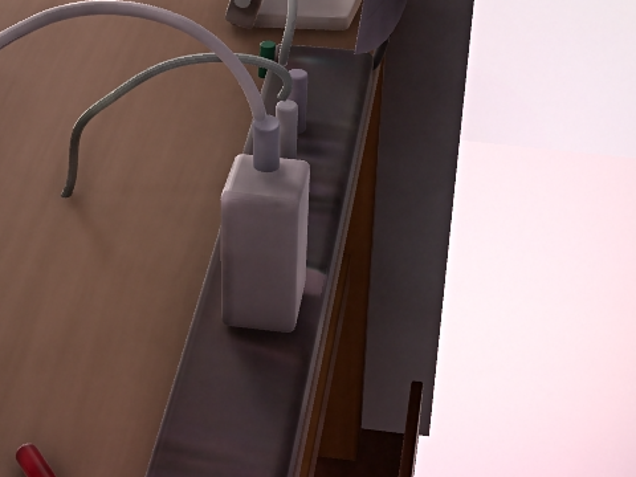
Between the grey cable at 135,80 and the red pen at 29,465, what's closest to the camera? the red pen
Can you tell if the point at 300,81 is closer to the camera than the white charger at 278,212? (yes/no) no
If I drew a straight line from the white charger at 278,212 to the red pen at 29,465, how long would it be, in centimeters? about 11.6 cm
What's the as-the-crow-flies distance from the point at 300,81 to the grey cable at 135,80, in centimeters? about 7.0 cm
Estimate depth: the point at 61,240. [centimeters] about 63.1 cm
